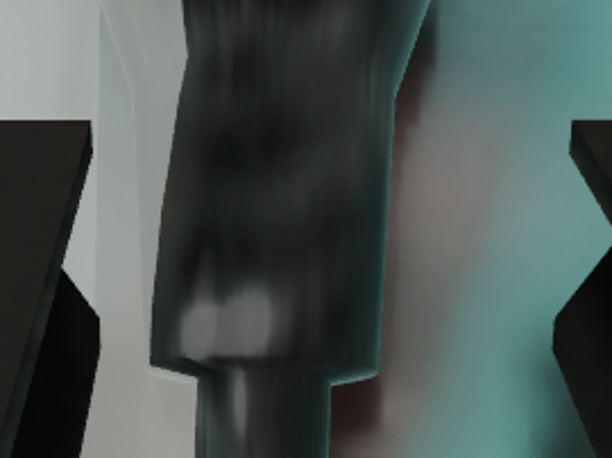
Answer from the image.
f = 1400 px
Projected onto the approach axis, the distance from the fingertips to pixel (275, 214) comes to 0.9 centimetres.
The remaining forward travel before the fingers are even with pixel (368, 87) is 2.0 centimetres.
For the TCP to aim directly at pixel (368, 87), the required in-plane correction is 0.5 centimetres to the right and 0.6 centimetres up.
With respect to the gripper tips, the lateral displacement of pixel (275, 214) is 0.4 centimetres to the left.
